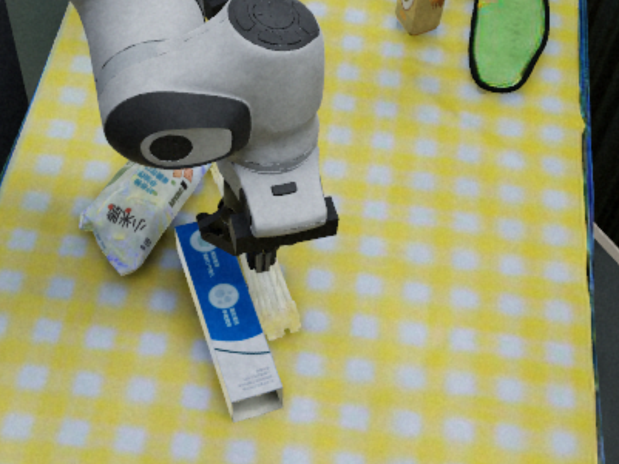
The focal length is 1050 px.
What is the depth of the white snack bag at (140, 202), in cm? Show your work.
Actual size ≈ 8.4 cm
Edge pixels: (109, 180), (169, 222)
Size in the image = √((169 − 109)² + (222 − 180)²) = 73 px
Distance = focal length × actual size / size in the image = 1050 × 8.4 / 73 = 120.8 cm
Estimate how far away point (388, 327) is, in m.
1.139
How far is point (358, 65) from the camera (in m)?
1.365
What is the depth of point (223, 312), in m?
1.074
